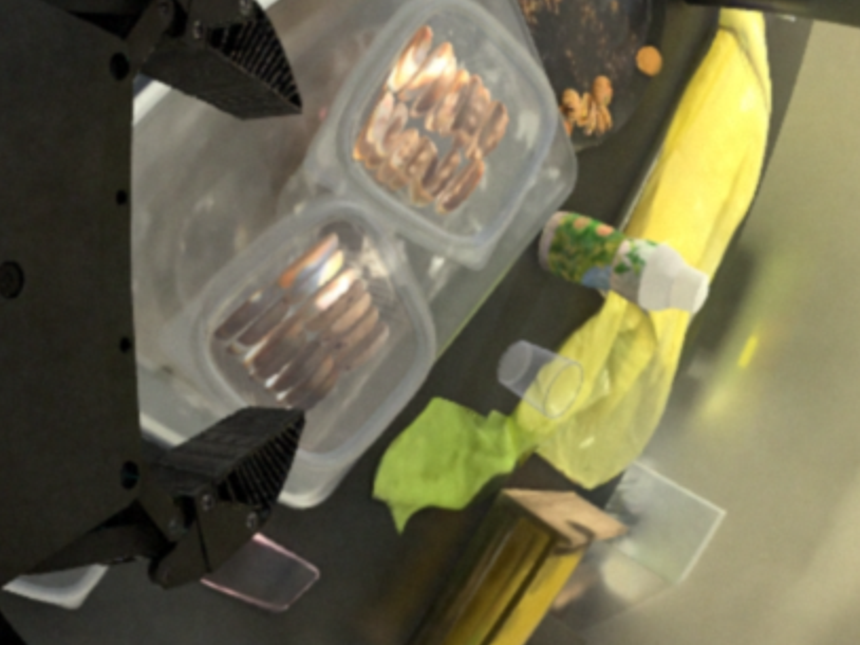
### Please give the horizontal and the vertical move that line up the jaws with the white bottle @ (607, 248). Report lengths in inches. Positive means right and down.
(7, 0)

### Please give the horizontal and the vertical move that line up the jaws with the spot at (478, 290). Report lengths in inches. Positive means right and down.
(2, 1)

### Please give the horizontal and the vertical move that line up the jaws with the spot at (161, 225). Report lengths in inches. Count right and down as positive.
(-3, -1)

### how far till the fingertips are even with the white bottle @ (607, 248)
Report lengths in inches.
14

